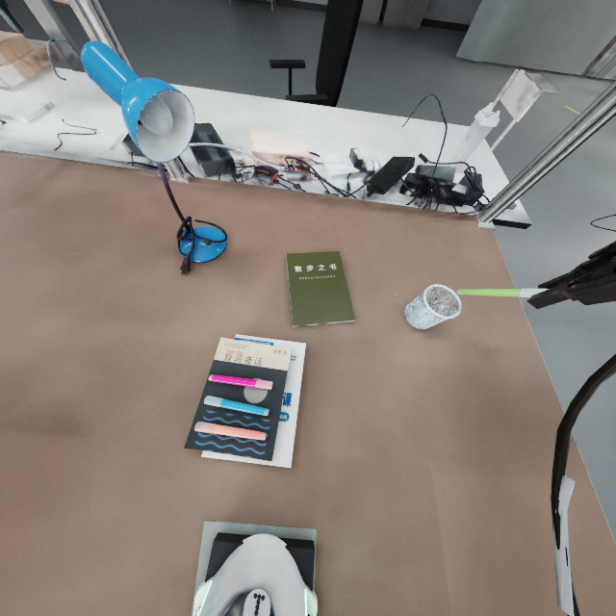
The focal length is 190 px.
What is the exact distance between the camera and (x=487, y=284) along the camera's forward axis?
0.600 m

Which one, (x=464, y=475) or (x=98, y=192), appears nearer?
(x=464, y=475)

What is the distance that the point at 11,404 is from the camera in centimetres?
39.4

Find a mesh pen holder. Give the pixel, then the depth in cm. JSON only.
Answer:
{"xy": [412, 320], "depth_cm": 51.1}

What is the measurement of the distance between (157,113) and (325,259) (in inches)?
17.35

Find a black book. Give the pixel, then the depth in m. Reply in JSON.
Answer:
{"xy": [256, 367], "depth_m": 0.409}

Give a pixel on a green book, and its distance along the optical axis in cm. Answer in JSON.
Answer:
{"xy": [318, 292], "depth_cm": 53.8}

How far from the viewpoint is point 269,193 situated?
0.711m

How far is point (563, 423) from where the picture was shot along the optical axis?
106mm

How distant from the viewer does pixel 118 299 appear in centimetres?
50.2

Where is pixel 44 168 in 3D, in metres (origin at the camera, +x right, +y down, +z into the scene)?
(-0.972, -0.513, 0.691)

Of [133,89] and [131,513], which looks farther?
[131,513]

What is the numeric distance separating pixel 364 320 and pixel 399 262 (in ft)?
0.833

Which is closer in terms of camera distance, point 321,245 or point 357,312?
point 357,312

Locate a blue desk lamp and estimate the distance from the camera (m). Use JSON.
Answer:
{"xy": [168, 119], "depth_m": 0.304}

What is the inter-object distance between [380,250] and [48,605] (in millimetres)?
983

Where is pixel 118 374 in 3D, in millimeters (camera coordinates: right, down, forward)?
(-433, 153, 429)

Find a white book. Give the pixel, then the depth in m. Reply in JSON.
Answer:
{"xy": [290, 398], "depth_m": 0.400}

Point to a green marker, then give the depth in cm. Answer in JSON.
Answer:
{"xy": [511, 292], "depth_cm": 34.3}

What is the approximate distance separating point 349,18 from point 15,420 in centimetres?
209.3

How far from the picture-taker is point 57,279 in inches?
20.29

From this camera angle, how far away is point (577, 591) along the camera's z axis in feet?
1.094

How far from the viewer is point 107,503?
1.122 ft
